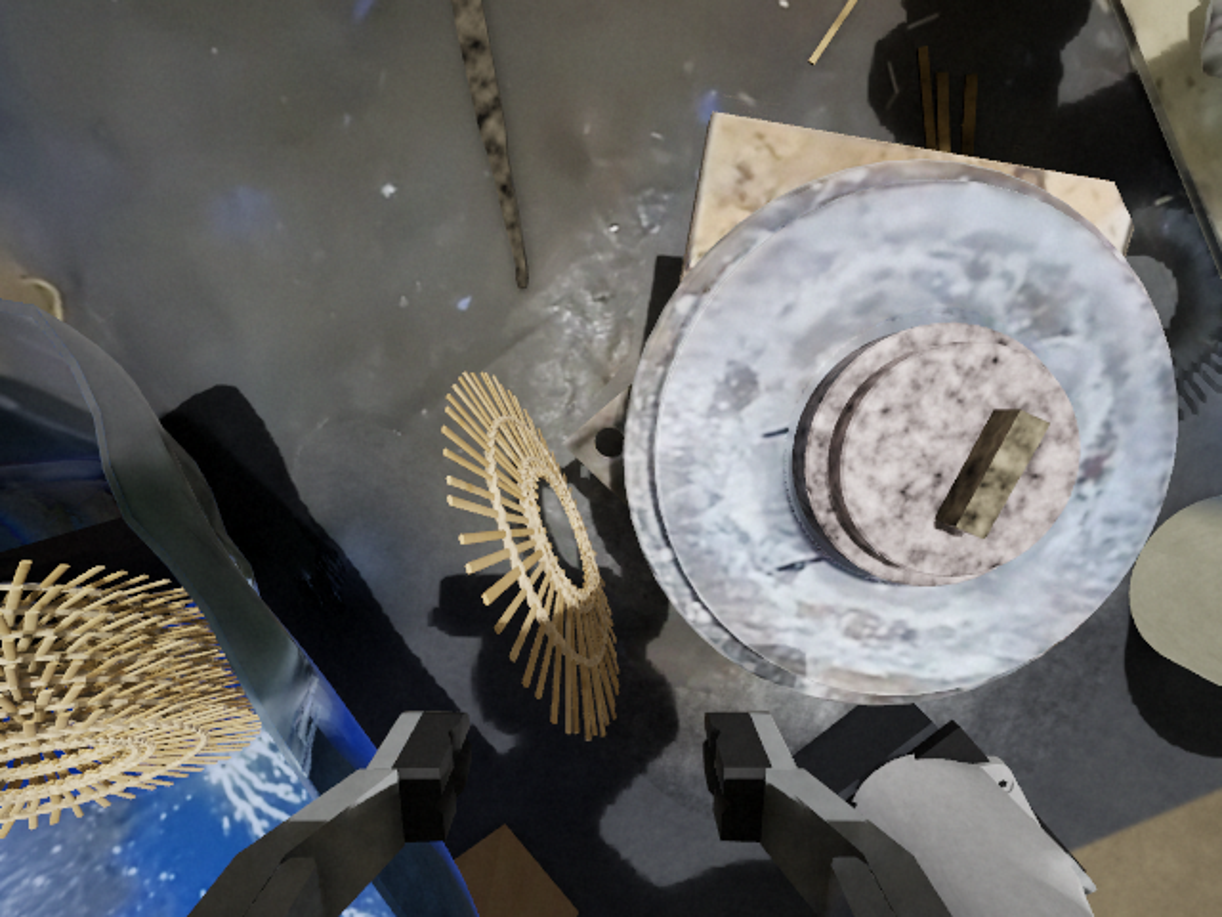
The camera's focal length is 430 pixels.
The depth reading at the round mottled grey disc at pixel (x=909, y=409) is 14.8 centimeters.
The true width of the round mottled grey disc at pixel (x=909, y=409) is 22.2 centimeters.
